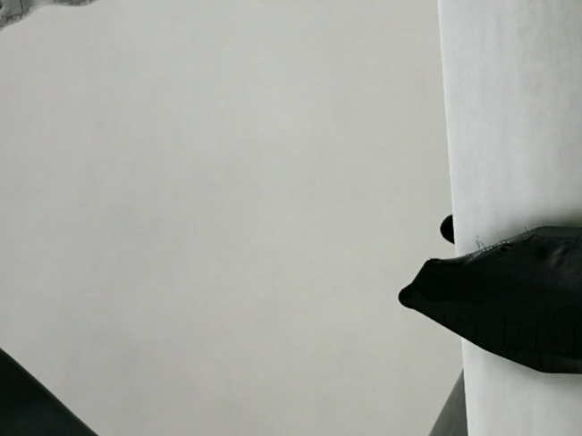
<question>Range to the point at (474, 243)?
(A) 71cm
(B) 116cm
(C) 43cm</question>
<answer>(C) 43cm</answer>
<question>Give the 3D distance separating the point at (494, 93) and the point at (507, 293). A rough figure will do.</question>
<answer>4cm</answer>
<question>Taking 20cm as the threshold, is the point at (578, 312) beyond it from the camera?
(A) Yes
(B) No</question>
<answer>(A) Yes</answer>
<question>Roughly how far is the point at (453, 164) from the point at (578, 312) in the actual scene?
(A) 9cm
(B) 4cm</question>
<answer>(B) 4cm</answer>
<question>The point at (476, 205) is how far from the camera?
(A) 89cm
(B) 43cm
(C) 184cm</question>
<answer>(B) 43cm</answer>
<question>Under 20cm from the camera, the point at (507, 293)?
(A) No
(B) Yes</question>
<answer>(A) No</answer>
